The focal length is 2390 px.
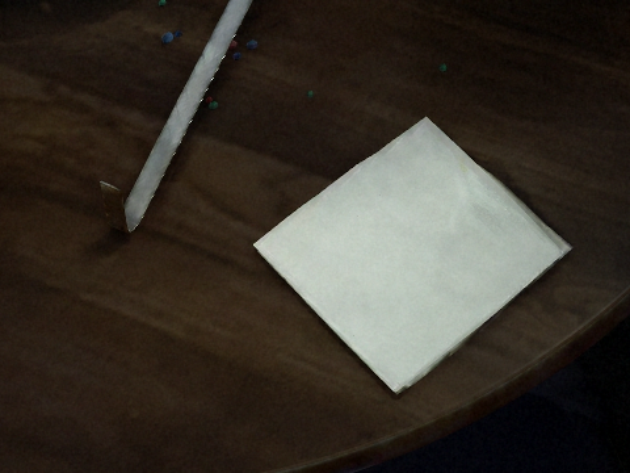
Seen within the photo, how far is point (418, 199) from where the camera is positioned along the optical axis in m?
1.300

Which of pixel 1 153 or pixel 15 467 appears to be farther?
pixel 1 153

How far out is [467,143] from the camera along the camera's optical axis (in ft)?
4.328

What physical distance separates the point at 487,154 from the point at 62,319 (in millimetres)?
250

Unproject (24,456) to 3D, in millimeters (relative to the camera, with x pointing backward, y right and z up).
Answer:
(-1249, -152, -115)

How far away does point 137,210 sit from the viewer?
1.315m

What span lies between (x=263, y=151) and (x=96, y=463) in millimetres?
206

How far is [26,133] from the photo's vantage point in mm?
1356

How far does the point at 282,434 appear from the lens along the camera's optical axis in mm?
1240

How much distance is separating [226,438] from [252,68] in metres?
0.233

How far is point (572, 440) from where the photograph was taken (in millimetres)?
1679

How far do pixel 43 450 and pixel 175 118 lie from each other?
203 millimetres

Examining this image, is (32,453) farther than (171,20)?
No

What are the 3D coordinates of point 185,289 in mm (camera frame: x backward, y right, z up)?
(-1291, -70, -29)

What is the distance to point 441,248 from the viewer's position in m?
1.280

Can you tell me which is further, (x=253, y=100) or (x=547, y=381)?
(x=547, y=381)

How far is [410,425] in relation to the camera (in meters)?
1.234
